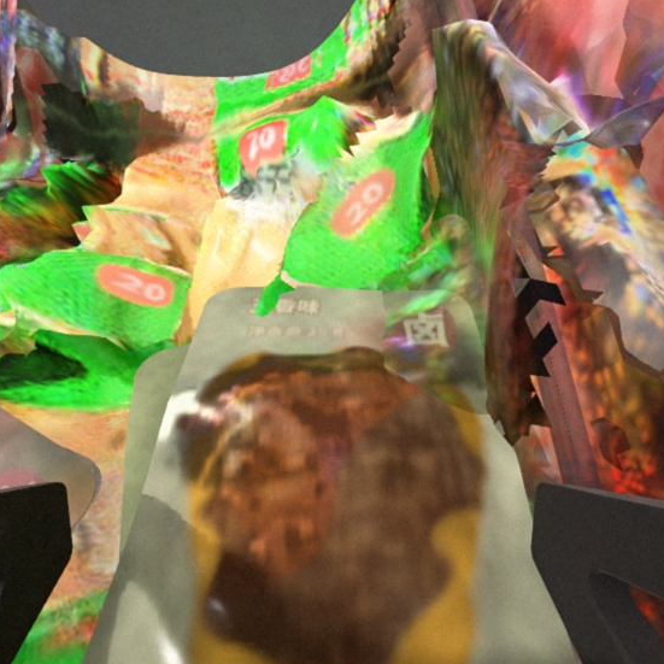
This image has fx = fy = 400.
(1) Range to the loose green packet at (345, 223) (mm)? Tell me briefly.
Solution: About 126 mm from the camera.
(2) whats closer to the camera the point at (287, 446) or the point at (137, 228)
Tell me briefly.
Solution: The point at (287, 446) sits closer.
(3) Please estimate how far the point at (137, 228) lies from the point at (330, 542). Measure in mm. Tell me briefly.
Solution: About 141 mm, straight-line.
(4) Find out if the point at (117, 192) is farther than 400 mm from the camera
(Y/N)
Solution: N.
